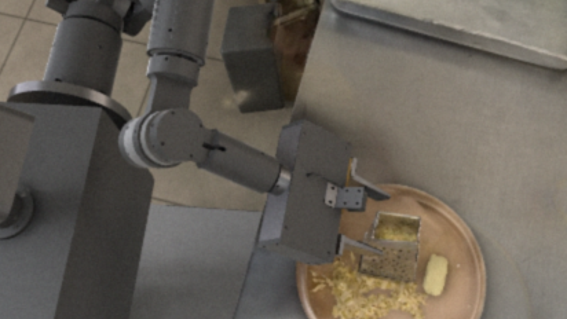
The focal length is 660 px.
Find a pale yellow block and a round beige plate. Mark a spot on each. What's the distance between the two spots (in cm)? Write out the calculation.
Pale yellow block: at (438, 263), depth: about 98.8 cm
Round beige plate: at (453, 242), depth: about 101.2 cm
Difference in the image plane: about 4.0 cm
Depth difference = 101.2 - 98.8 = 2.4 cm
Total distance = sqrt(difference in the image plane^2 + depth difference^2) = sqrt(4.0^2 + 2.4^2) = 4.7 cm
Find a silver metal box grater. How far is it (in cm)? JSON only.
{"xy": [403, 249], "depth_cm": 88.1}
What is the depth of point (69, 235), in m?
0.757
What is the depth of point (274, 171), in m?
0.747
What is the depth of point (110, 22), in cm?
95.4
